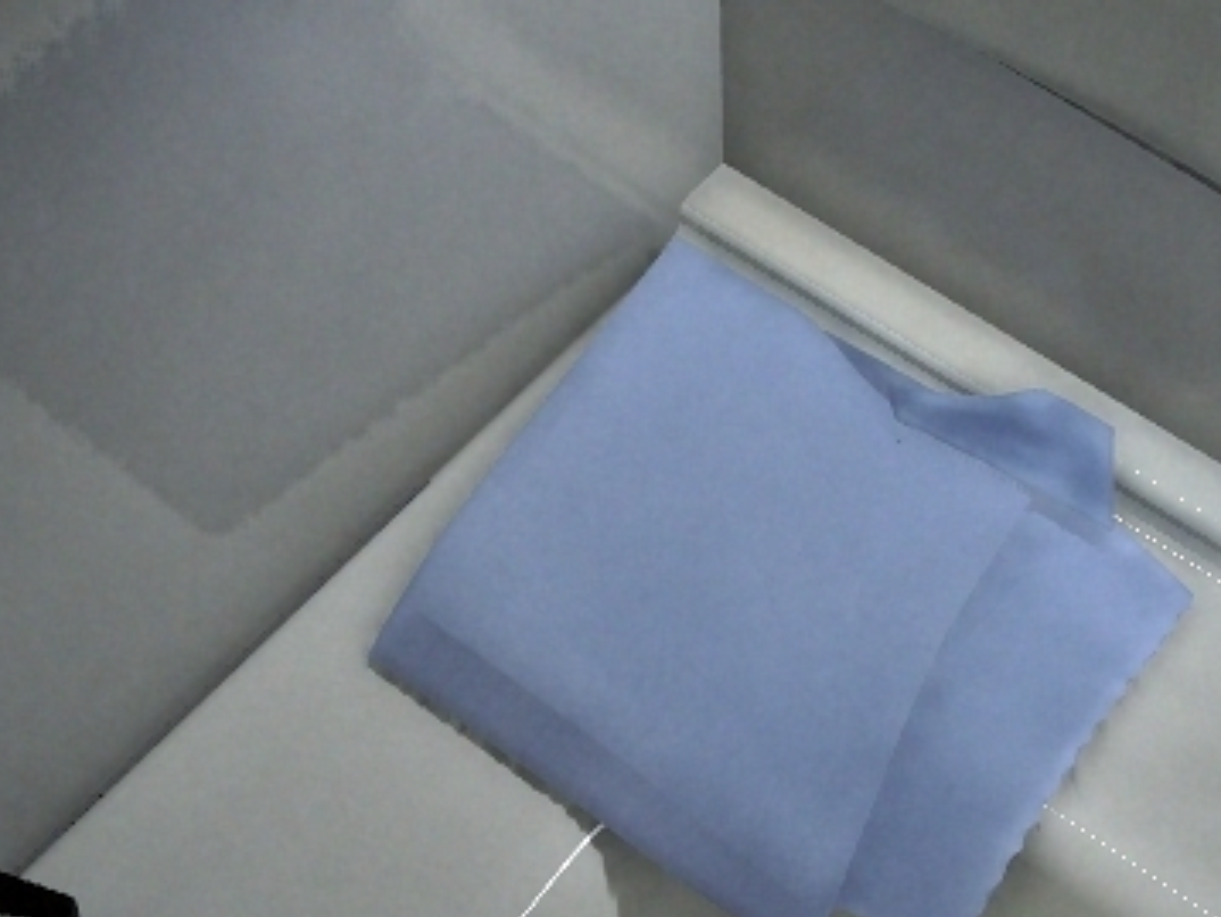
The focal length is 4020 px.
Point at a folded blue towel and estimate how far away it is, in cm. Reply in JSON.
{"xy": [752, 686], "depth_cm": 101.5}
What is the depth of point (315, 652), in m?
1.047
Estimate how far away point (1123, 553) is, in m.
1.033
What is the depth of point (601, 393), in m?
1.067
